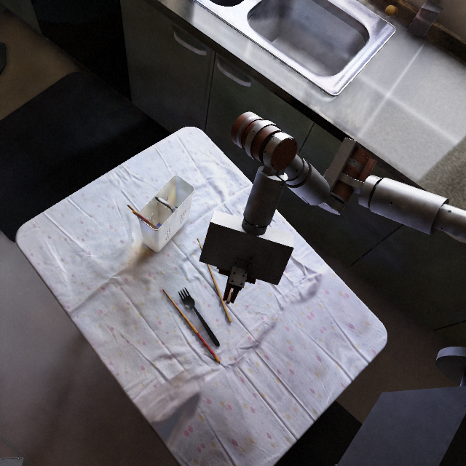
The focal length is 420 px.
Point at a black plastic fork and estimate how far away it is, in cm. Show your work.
Location: (186, 302)
Opposite edges: (180, 290), (219, 345)
Apparent span = sqrt((219 - 180)^2 + (345 - 290)^2) = 67 px
True span: about 17.1 cm
Depth = focal length * true span / apparent span = 420 * 17.1 / 67 = 107.2 cm
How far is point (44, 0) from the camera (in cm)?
185.8
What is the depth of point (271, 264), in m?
0.705
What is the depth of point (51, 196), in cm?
192.3
